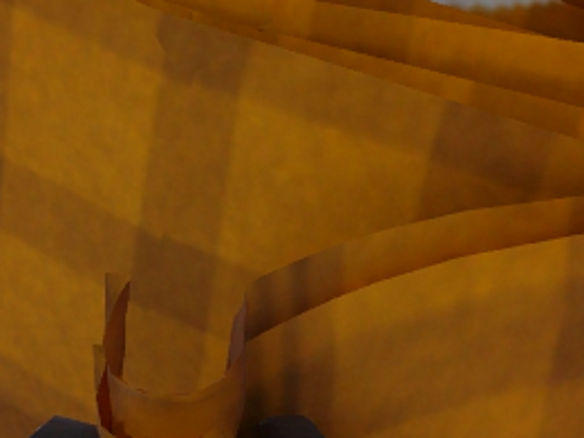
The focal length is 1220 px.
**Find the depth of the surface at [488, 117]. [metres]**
Approximately 0.151 metres.

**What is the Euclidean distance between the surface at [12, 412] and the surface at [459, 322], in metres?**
Estimated: 0.119 metres.

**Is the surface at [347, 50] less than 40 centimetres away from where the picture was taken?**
yes

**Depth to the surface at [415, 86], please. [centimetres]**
15.7 centimetres or so.

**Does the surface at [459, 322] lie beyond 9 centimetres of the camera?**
yes

